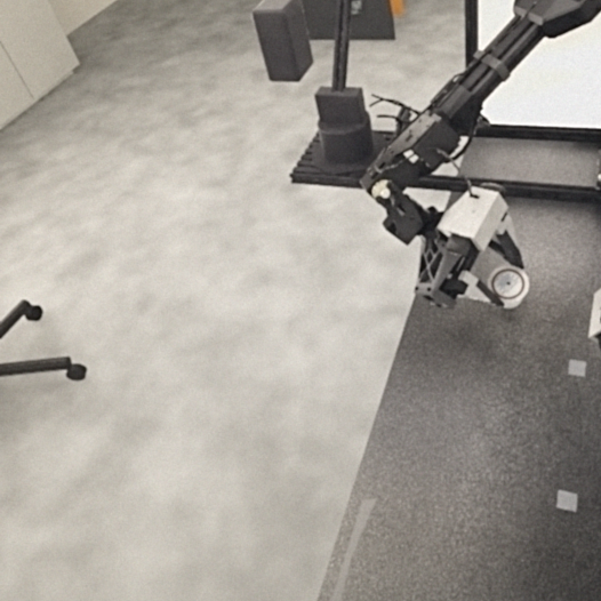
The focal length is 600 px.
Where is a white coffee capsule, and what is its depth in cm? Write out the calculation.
Location: (512, 289)
Endpoints: (496, 268), (522, 299)
Span in pixels = sqrt((522 - 496)**2 + (299 - 268)**2) = 40 px
Actual span ~ 5.1 cm
Depth = focal length * actual span / span in pixels = 600 * 5.1 / 40 = 76.5 cm
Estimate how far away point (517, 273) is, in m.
0.765
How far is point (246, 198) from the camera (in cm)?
234.3
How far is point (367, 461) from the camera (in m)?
0.681
